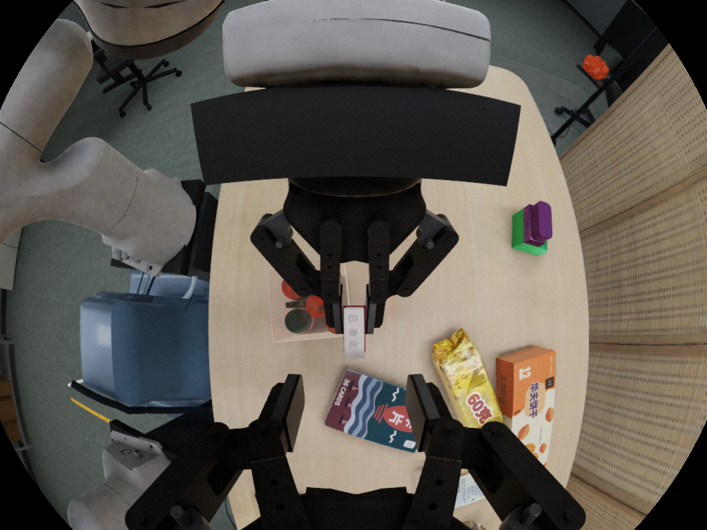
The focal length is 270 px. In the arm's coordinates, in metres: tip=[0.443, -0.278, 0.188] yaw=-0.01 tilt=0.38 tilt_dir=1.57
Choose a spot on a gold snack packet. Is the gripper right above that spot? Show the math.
Gold snack packet: pixel (460, 381)
Going straight down, the gripper lands at: (354, 342)
Offset right in the image ≈ 0.144 m
Offset up in the image ≈ -0.055 m
Image right, in the arm's axes = (cos(yaw), sin(yaw)) = (cos(-0.01), sin(-0.01)) = (1.000, -0.010)
Image up, in the arm's axes = (-sin(yaw), cos(yaw)) = (0.010, 1.000)
Move = offset right × image right + offset up × image up = 0.144 × (1.000, -0.010) + (-0.055) × (0.010, 1.000) = (0.143, -0.056) m
Target = tip + move = (0.443, -0.278) + (0.143, -0.056) = (0.586, -0.334) m
Length of the move = √(0.143² + (-0.056)²) = 0.154 m
Lined up (within 0.02 m)? 0.154 ≥ 0.02, so no
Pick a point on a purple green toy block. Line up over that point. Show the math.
Purple green toy block: pixel (538, 224)
Going straight down, the gripper lands at: (354, 342)
Offset right in the image ≈ 0.272 m
Offset up in the image ≈ 0.161 m
Image right, in the arm's axes = (cos(yaw), sin(yaw)) = (cos(-0.01), sin(-0.01)) = (1.000, -0.010)
Image up, in the arm's axes = (-sin(yaw), cos(yaw)) = (0.010, 1.000)
Move = offset right × image right + offset up × image up = 0.272 × (1.000, -0.010) + 0.161 × (0.010, 1.000) = (0.274, 0.158) m
Target = tip + move = (0.443, -0.278) + (0.274, 0.158) = (0.717, -0.120) m
Length of the move = √(0.274² + 0.158²) = 0.316 m
Lined up before the move (within 0.02 m)? 0.316 ≥ 0.02, so no
